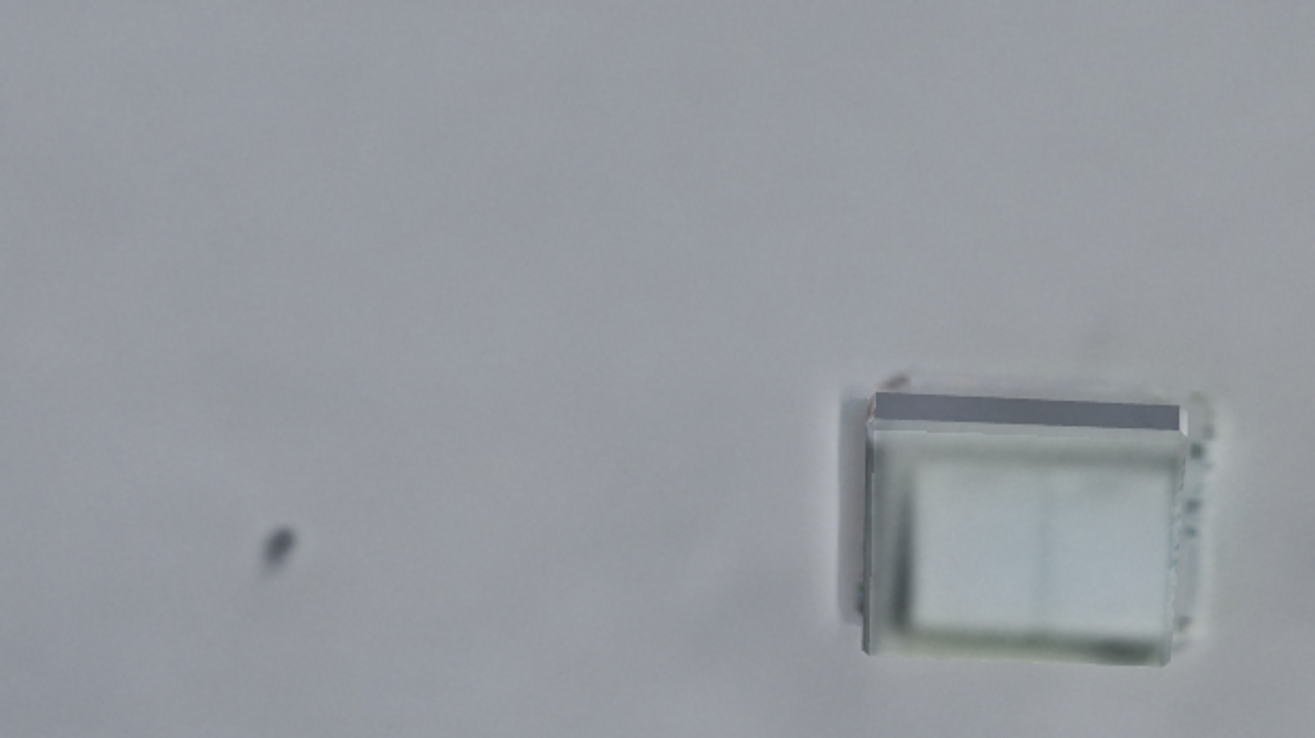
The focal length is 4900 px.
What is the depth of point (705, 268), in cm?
126.4
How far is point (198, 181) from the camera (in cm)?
125.6
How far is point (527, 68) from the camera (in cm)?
122.6
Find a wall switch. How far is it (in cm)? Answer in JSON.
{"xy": [970, 524], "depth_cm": 129.8}
